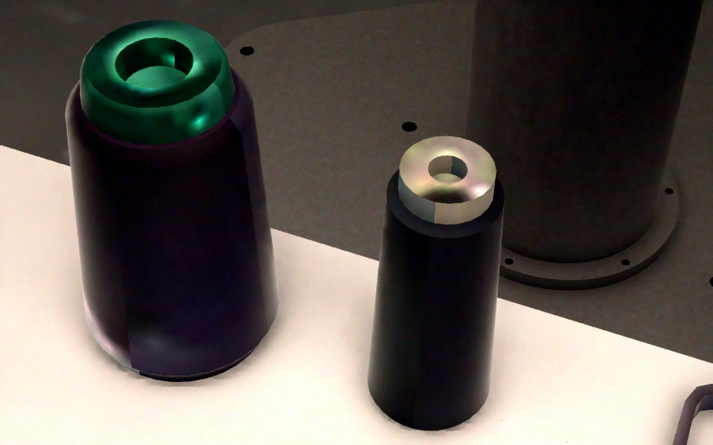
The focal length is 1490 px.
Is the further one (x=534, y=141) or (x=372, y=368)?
(x=534, y=141)

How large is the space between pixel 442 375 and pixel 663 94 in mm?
618

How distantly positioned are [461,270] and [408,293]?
2.0cm

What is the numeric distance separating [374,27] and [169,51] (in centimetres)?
91.0

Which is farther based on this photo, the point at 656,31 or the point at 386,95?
the point at 386,95

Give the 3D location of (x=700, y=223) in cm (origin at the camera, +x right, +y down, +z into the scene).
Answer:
(27.2, 0.1, 118.1)

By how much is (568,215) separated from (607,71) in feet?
0.457

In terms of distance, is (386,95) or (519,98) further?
(386,95)

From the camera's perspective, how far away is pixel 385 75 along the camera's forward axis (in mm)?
1299

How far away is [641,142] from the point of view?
3.468ft

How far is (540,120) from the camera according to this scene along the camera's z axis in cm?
103.7

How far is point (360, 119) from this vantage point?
126.0 centimetres

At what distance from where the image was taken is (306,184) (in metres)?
1.206

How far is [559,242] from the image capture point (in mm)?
1118

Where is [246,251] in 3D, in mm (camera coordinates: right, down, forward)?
(-34, 9, 468)

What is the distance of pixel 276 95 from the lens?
4.197 ft

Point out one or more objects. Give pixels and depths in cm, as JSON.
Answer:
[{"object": "slim black cylinder", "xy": [442, 283], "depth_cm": 43.2}, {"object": "dark green-topped cylinder", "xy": [162, 140], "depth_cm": 42.8}, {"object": "dark metallic clipper", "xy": [699, 402], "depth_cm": 48.2}]

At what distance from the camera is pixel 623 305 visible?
112.1 centimetres
